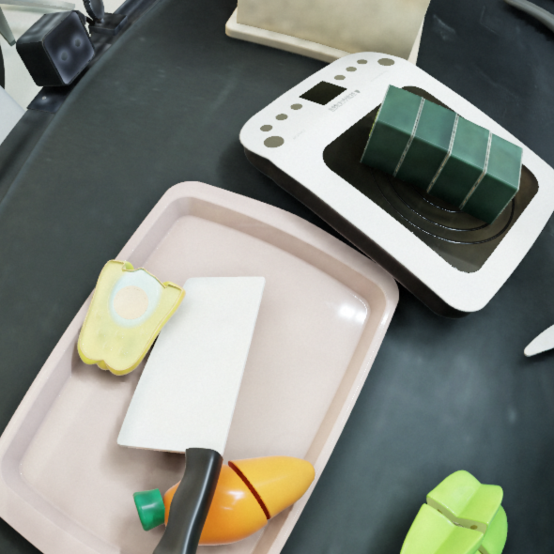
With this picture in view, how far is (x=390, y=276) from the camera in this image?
0.313m

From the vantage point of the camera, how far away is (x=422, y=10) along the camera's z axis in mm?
360

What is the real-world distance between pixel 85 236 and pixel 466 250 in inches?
8.69

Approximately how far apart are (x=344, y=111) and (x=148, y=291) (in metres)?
0.171

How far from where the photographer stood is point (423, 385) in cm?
29.9

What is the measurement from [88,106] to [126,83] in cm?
3.5

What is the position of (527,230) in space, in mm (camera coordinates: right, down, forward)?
(154, -34, 321)

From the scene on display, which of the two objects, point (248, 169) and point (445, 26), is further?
point (445, 26)

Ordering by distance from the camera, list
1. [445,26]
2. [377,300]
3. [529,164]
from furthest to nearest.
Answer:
1. [445,26]
2. [529,164]
3. [377,300]

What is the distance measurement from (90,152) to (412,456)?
274 mm

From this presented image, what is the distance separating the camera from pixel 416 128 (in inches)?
11.53

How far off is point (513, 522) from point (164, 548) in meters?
0.196

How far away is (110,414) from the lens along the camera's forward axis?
10.47 inches

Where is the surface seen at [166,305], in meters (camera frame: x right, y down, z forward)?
(-0.056, 0.014, 0.278)

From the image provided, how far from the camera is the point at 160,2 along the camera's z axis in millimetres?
440

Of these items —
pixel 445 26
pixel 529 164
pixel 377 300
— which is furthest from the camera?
pixel 445 26

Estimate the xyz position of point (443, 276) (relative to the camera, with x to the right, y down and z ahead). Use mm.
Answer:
(90, -3, 294)

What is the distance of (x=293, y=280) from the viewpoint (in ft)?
1.039

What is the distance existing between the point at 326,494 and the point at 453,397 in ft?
0.308

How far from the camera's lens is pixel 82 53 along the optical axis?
1.217 feet

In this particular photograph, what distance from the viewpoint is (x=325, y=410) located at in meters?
0.282

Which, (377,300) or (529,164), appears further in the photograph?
(529,164)

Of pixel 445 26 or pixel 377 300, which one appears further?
pixel 445 26
